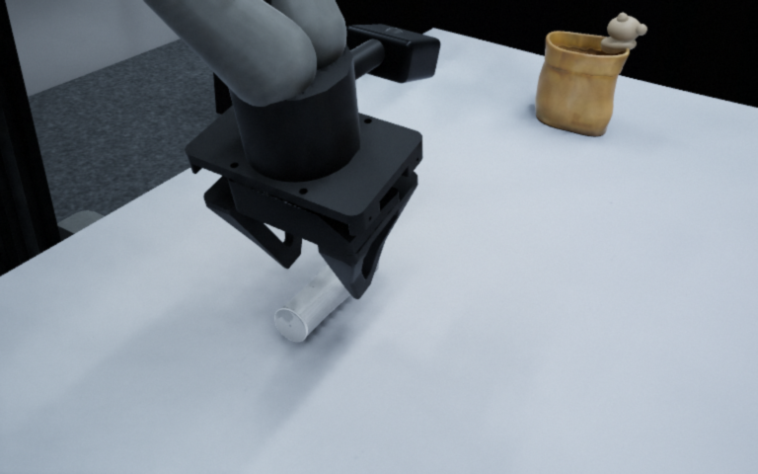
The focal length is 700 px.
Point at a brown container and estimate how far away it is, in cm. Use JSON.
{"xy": [573, 77], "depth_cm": 63.8}
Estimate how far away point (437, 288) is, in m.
0.455
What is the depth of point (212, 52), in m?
0.274
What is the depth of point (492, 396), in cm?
38.0
